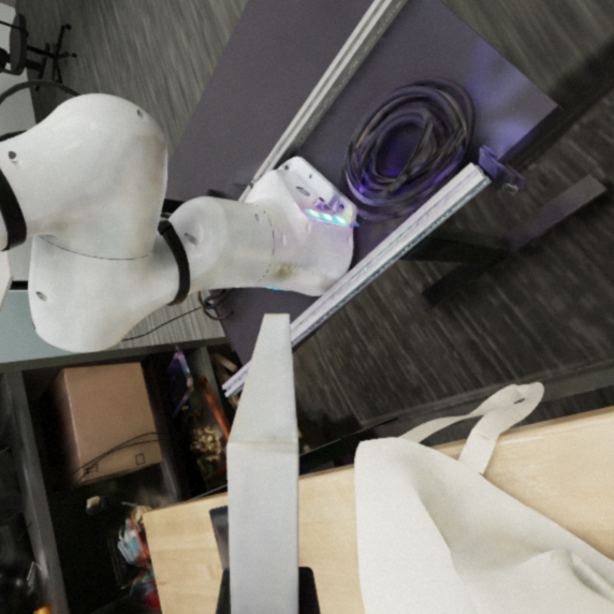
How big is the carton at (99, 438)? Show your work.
Actual span ≈ 34.6 cm
Endpoints: (83, 367), (108, 478)
Span in the image = sqrt((108 - 83)^2 + (478 - 367)^2) = 114 px
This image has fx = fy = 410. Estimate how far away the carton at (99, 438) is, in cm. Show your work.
Distance from the camera = focal length * actual span / span in the image = 410 * 34.6 / 114 = 124.4 cm
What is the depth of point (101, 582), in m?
1.441
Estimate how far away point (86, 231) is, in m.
0.351
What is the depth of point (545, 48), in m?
1.187
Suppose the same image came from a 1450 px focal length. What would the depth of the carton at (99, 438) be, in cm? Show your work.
Distance from the camera = focal length * actual span / span in the image = 1450 * 34.6 / 114 = 440.1 cm
